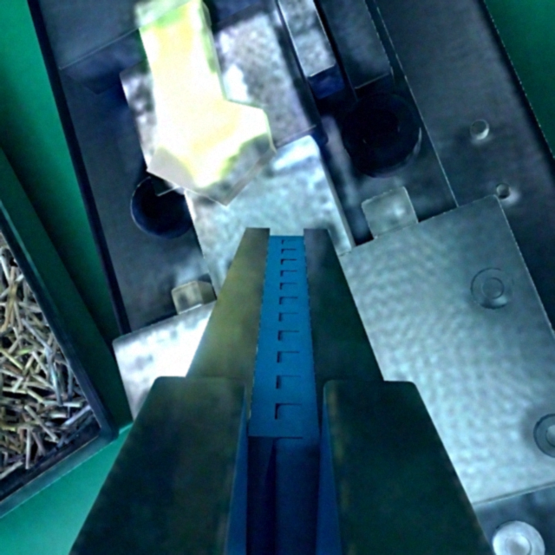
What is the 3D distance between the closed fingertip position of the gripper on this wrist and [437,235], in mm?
47

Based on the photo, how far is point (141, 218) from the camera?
0.140m

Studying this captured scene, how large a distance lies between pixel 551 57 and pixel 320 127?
0.154 meters

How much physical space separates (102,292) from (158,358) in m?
0.155

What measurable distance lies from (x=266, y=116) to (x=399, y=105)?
0.098 feet

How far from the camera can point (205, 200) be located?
133 millimetres

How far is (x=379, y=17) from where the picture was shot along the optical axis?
136 millimetres

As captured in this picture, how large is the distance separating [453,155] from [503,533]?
0.115m

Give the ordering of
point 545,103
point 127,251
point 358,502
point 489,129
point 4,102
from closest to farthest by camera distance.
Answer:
point 358,502 → point 127,251 → point 489,129 → point 545,103 → point 4,102

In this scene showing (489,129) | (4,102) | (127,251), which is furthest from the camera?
(4,102)

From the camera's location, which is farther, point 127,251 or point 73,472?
point 73,472

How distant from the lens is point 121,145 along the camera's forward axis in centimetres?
15.3

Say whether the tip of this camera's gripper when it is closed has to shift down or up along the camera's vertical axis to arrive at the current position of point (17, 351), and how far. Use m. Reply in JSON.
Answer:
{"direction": "down", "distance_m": 0.036}

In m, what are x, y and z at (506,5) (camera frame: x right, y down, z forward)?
(0.096, -0.115, 0.236)

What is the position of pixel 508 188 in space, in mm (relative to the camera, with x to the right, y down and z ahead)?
(72, -28, 174)

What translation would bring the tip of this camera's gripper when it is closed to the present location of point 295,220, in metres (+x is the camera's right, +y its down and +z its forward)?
(0.003, -0.014, 0.041)

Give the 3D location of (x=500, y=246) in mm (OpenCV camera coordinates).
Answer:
(46, -6, 114)

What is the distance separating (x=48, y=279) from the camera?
256 mm

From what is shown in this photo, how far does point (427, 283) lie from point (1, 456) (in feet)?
0.805

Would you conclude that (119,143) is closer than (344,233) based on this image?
No

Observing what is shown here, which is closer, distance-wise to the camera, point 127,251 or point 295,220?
point 295,220

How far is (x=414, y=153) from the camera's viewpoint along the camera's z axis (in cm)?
12.7

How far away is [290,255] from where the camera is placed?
7.4cm

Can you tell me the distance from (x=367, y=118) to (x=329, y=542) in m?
0.110

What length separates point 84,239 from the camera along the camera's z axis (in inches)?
11.11

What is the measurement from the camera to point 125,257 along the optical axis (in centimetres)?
15.0

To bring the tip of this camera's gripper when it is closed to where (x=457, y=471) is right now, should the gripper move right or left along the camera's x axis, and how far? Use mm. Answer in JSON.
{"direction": "right", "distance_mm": 35}
